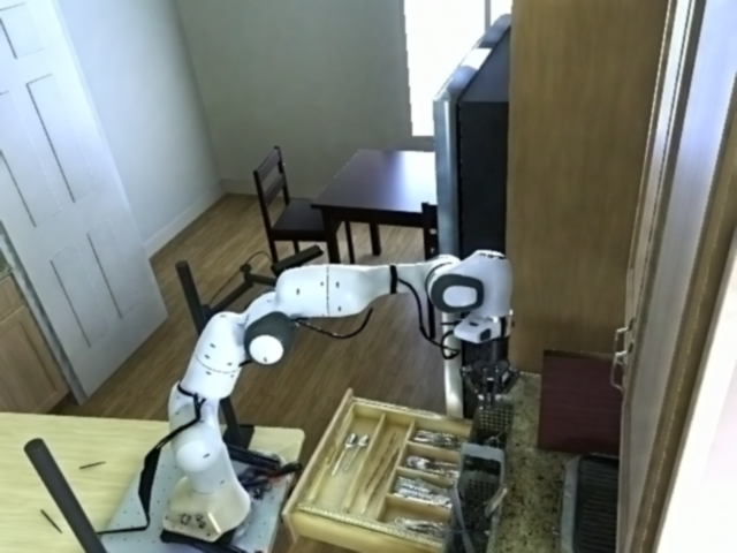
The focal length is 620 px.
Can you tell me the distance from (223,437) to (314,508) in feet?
1.369

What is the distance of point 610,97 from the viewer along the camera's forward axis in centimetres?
125.7

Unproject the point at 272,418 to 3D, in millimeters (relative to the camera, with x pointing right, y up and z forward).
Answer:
(-483, -715, 3093)

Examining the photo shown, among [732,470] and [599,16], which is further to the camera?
[599,16]

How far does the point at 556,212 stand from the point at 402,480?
853 millimetres

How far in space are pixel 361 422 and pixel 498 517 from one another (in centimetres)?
59.5

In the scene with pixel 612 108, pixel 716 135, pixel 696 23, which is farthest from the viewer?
pixel 612 108

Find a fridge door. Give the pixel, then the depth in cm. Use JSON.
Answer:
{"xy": [445, 93], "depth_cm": 144.3}

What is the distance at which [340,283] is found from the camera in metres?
1.254

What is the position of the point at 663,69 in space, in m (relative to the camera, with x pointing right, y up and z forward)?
(0.529, 0.370, 1.101)

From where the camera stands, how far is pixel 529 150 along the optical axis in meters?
1.377

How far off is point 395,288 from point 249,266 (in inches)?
31.76

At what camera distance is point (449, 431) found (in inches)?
72.90

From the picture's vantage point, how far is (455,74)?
1566 millimetres

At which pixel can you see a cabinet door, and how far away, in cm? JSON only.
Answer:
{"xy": [709, 226], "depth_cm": 45.3}

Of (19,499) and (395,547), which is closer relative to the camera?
(395,547)

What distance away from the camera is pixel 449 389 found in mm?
1901

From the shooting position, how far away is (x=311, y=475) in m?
1.732

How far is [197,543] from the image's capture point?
156.8 centimetres

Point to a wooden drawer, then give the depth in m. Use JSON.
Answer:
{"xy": [328, 514], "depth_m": 1.618}
